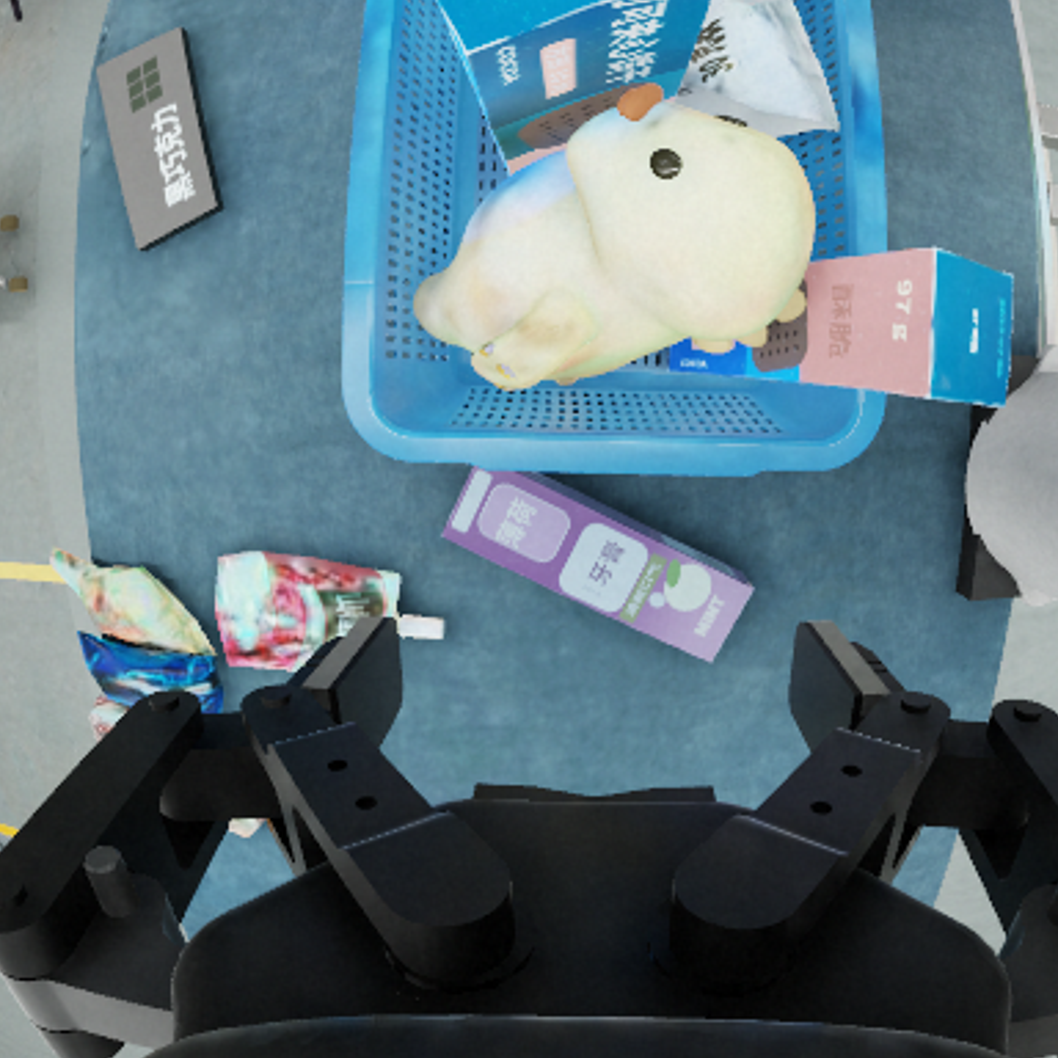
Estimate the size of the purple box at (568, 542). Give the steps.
Real size ≈ 18.2 cm
Opposite edges: (462, 490), (732, 623)
Size in the image = √((732 - 462)² + (623 - 490)²) = 301 px
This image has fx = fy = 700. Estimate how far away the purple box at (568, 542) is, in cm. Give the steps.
Depth = focal length × real size / size in the image = 700 × 18.2 / 301 = 42.3 cm
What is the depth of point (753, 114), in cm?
32.5
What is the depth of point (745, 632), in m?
0.457
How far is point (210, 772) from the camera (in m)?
0.092
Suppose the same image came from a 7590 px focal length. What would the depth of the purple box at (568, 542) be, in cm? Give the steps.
Depth = focal length × real size / size in the image = 7590 × 18.2 / 301 = 458.9 cm
